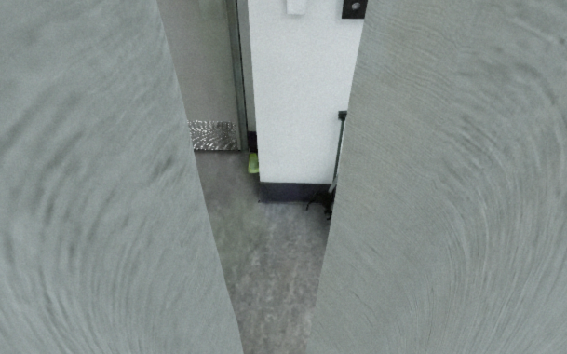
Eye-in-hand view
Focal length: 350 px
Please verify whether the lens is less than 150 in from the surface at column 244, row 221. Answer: Yes.
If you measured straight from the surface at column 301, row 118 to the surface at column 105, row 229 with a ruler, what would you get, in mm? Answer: About 1425 mm.
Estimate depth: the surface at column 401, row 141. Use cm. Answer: About 16.0 cm.
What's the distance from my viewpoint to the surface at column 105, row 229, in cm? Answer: About 6.1 cm.
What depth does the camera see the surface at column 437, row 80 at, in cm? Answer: About 13.1 cm.
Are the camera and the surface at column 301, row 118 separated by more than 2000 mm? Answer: No.
